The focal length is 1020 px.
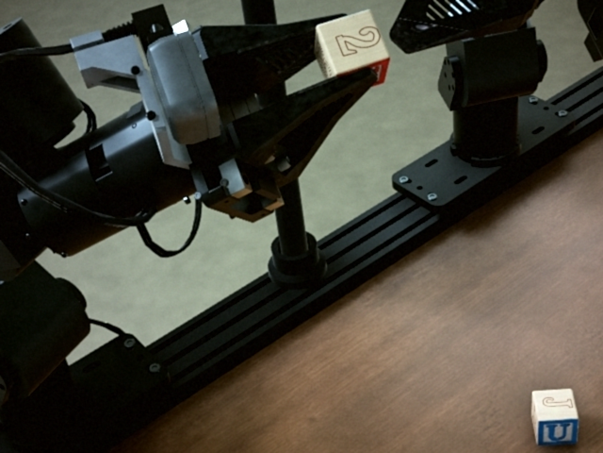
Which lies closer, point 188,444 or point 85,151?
point 85,151

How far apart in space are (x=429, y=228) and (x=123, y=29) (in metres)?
0.533

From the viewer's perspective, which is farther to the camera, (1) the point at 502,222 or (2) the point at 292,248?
(1) the point at 502,222

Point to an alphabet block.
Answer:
[344,36]

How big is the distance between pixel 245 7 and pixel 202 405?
0.329 metres

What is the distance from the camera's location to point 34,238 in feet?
1.952

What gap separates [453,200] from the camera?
961mm

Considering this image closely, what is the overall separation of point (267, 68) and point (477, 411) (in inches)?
15.24

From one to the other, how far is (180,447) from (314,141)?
372mm

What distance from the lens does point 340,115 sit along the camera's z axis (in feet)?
1.775

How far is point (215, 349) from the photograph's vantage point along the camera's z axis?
87.7 centimetres

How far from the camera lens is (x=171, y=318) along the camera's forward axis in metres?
2.019

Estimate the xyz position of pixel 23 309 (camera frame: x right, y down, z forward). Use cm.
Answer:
(-19.3, 5.7, 70.9)

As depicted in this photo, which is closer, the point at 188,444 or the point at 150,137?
the point at 150,137

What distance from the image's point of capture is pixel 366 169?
2.311 m

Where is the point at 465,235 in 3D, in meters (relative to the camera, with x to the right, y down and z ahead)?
(0.157, 0.009, 0.977)

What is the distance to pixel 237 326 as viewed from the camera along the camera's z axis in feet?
2.937

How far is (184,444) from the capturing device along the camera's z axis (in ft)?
2.709
